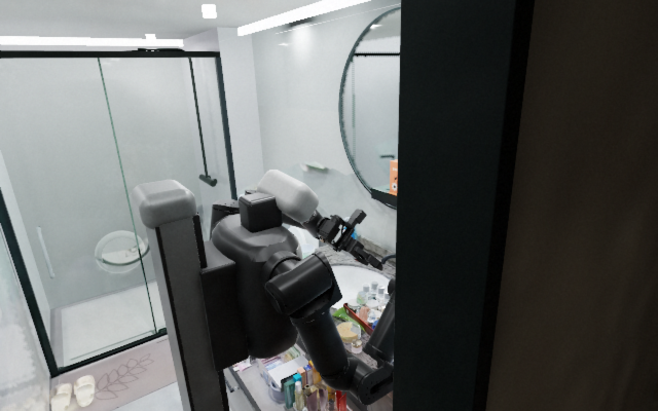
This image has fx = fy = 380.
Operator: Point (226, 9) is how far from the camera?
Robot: 1866 millimeters
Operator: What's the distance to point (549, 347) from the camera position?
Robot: 725 millimeters
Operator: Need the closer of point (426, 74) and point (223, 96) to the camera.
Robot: point (426, 74)
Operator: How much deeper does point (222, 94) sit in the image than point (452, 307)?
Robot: 2000 millimeters
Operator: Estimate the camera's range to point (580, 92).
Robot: 553 millimeters
